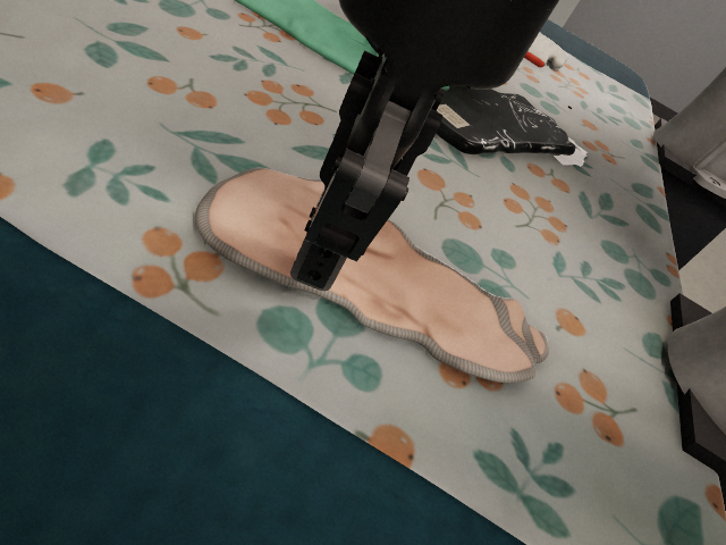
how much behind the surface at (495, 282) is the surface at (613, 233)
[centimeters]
13.4
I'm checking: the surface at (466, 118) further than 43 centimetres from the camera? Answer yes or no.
yes
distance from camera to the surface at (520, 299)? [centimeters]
39.7
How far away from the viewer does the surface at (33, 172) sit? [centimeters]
29.9
